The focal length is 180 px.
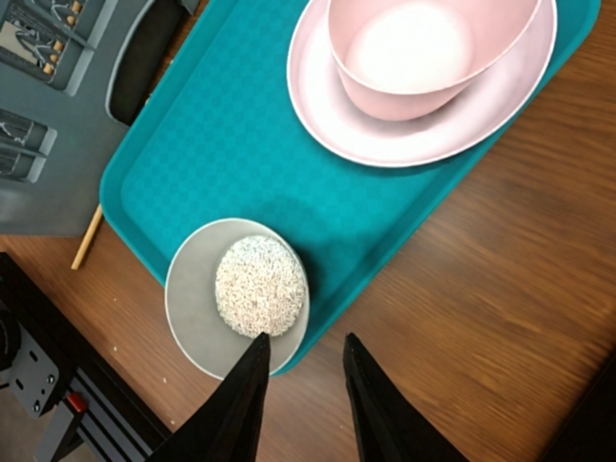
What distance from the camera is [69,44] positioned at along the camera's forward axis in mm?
169

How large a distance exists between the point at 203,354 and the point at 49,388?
21.6 centimetres

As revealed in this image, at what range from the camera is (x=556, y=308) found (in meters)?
0.136

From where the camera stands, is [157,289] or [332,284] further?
[157,289]

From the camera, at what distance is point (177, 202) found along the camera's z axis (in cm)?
20.8

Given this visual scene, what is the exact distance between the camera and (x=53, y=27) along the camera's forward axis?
185 mm

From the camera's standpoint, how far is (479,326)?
146 mm

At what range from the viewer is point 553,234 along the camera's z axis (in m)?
0.138

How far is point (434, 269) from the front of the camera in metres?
0.154

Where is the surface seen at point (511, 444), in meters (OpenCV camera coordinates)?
(0.154, 0.162, 0.139)

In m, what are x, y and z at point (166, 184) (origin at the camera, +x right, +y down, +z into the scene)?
(-0.164, -0.054, 0.213)

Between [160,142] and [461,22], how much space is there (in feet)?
1.017

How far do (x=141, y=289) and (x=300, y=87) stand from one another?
28.7cm

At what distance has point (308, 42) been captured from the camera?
0.564 ft

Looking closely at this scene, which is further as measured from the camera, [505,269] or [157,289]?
[157,289]

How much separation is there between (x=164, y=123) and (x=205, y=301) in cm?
21.2

